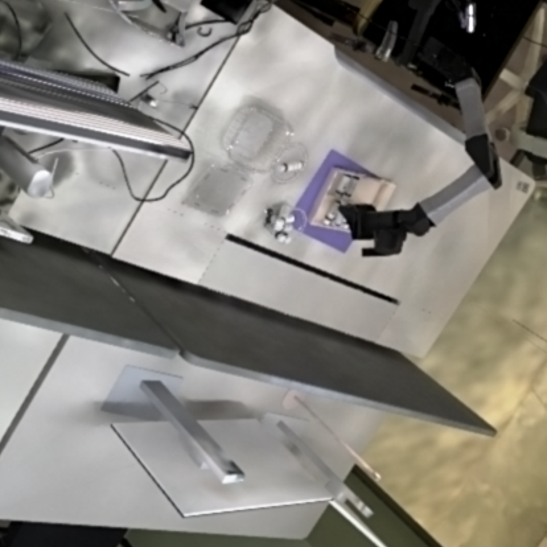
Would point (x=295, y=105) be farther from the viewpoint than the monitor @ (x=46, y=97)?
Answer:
Yes
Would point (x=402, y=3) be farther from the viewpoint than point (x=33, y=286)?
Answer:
Yes
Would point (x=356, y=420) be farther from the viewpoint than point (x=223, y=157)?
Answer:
Yes
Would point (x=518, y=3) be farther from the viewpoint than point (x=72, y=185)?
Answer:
Yes
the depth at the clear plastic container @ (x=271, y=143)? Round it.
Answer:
Around 2.6 m
